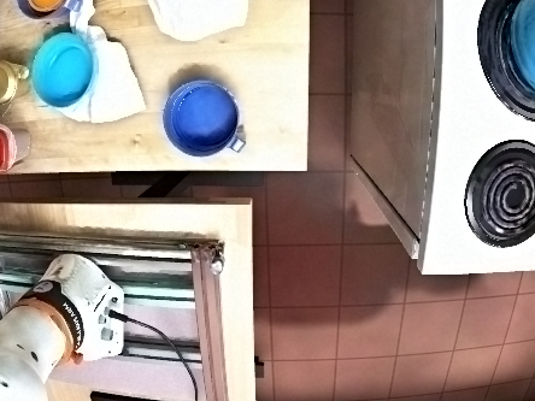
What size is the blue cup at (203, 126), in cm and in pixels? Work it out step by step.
Real size ≈ 10.9 cm
Edges: (194, 80), (209, 156)
Apparent size = √((209 - 194)² + (156 - 80)²) = 77 px
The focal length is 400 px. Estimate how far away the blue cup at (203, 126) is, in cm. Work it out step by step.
Distance = focal length × real size / apparent size = 400 × 10.9 / 77 = 56.6 cm
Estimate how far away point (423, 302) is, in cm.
171.1
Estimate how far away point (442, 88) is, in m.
0.557
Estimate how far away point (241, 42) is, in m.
0.541
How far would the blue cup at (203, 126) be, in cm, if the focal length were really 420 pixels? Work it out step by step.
Distance = focal length × real size / apparent size = 420 × 10.9 / 77 = 59.5 cm
